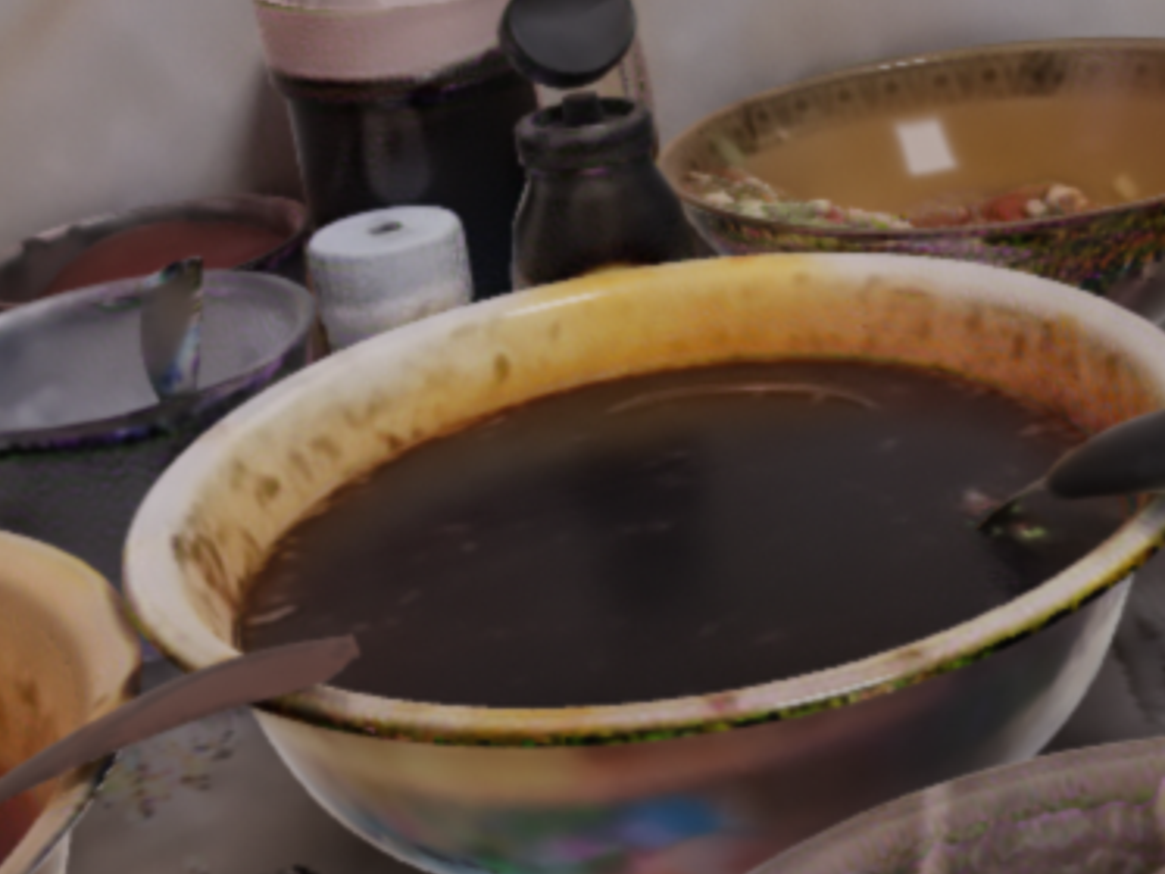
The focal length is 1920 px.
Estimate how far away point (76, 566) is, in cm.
39.3
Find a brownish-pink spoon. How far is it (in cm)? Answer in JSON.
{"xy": [282, 669], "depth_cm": 30.9}
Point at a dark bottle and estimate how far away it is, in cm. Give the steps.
Location: (570, 232)
Edges: (573, 93), (605, 272)
Apparent span = √((605 − 573)² + (272 − 93)²) = 182 px
True span ≈ 5.0 cm
Distance from the camera = focal length × true span / apparent span = 1920 × 5.0 / 182 = 52.7 cm
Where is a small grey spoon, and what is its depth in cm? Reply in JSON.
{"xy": [179, 341], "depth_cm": 43.7}
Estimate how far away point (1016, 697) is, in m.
0.348
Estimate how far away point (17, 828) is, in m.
0.373
